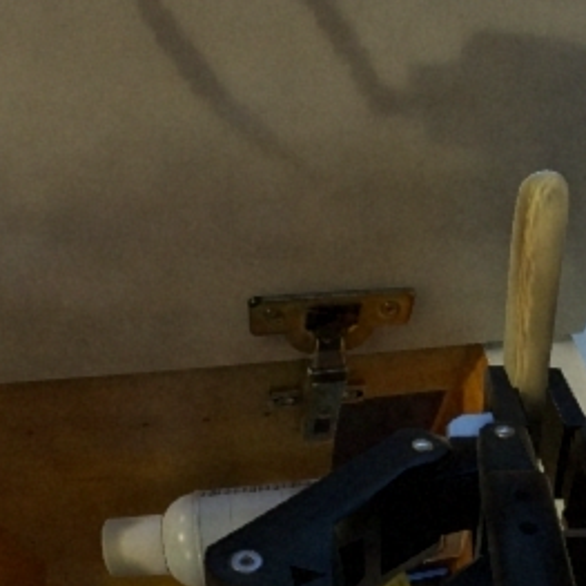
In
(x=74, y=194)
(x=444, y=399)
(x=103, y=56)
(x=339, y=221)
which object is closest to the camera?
(x=103, y=56)

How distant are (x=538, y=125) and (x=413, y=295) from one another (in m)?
0.080

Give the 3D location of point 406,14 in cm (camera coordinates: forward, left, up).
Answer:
(14.4, -2.8, 7.6)

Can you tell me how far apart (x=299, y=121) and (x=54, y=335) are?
0.125m

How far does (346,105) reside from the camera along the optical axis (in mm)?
164

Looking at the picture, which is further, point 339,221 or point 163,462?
point 163,462

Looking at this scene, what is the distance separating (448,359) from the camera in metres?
0.280

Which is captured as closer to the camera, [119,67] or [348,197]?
[119,67]

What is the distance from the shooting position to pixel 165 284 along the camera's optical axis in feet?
0.675

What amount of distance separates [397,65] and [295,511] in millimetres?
121

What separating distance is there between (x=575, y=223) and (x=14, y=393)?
25.8 centimetres

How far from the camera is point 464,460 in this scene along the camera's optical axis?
4.64 inches

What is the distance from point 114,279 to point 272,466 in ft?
0.606

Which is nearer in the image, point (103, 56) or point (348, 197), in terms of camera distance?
point (103, 56)

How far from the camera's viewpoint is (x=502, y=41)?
5.96 inches

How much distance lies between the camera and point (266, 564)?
85 millimetres

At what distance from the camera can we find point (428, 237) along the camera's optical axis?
8.05 inches

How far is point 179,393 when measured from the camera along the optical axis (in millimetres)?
273

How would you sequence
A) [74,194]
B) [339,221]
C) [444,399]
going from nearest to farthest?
[74,194], [339,221], [444,399]

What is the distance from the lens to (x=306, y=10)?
0.465ft

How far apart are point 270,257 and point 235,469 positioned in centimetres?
18.0

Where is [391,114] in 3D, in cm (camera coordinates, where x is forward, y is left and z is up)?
(16.7, -2.8, 5.3)

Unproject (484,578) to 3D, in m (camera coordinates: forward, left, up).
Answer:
(0.081, -0.029, -0.045)
